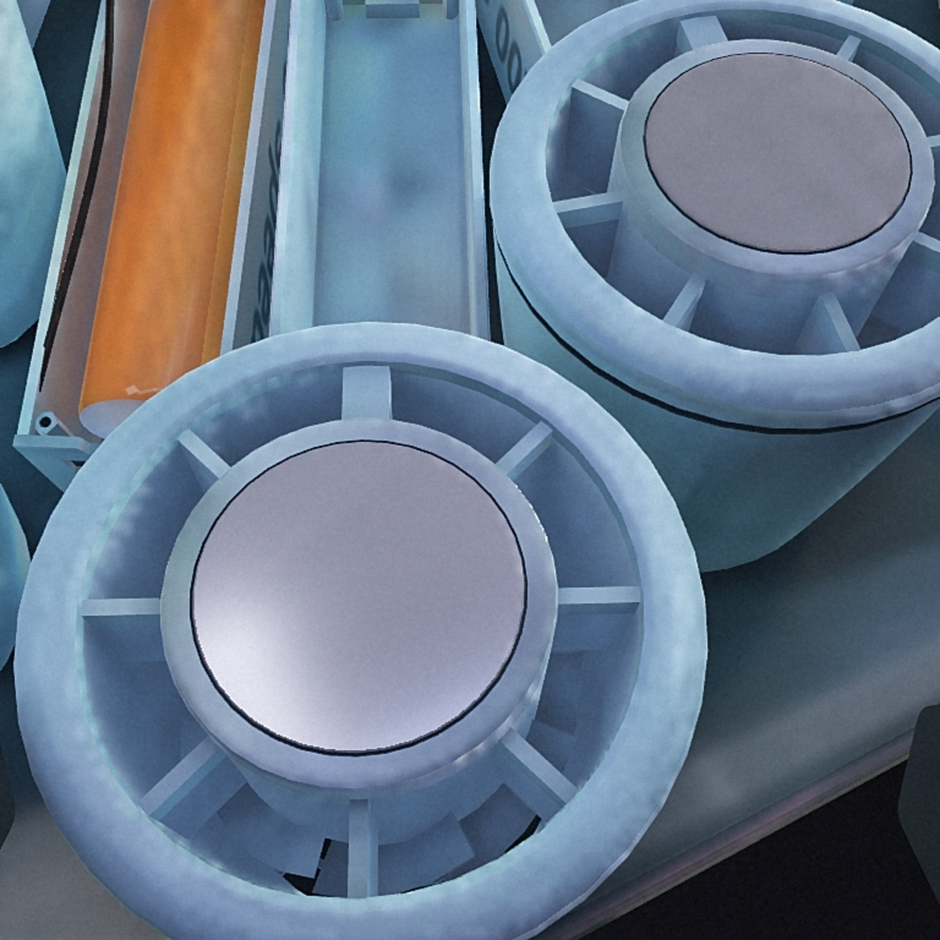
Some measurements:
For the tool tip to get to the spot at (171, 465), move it 27 mm left, 16 mm up and 22 mm forward.
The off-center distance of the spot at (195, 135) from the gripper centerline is 37 mm left.
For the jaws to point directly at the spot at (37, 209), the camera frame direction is up.
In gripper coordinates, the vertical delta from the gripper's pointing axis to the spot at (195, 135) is 35 mm up.
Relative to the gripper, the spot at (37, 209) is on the left.
